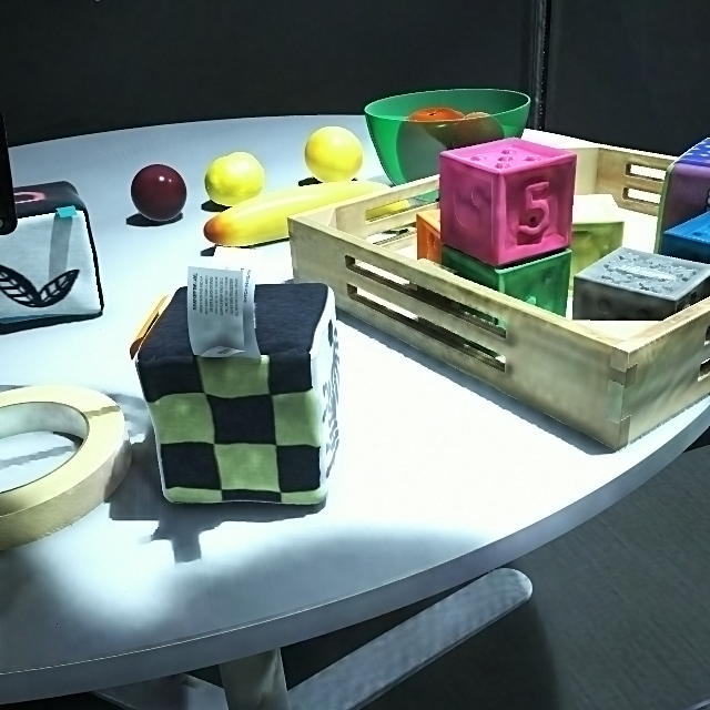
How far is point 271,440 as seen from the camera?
31.9cm

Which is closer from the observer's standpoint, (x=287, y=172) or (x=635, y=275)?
(x=635, y=275)

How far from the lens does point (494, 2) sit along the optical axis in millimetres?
1408

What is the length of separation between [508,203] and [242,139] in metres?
0.684

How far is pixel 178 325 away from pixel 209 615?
11.8cm

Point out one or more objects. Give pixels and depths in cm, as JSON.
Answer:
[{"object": "maroon plum", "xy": [150, 192], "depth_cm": 69.2}, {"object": "wooden tray", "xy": [570, 376], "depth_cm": 36.9}, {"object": "yellow lemon", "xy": [229, 171], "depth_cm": 72.1}, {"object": "yellow fruit", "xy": [343, 149], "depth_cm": 75.8}, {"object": "pink block", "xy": [495, 213], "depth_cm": 40.1}]

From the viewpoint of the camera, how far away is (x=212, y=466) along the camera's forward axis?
32.8 cm

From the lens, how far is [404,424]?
1.292ft

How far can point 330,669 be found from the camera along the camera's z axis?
44.23 inches

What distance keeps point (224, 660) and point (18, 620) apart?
8.0cm

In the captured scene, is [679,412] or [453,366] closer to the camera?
[679,412]

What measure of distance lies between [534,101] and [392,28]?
334 millimetres

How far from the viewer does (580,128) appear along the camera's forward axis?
1.542 metres

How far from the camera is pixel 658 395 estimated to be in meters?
0.366

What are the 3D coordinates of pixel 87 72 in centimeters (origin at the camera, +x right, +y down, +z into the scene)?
(-42.4, -44.7, 122.2)

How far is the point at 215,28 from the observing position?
1261 millimetres

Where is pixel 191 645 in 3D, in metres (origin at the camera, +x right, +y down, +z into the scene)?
(-0.059, 0.105, 0.279)

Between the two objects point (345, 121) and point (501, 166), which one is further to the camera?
point (345, 121)
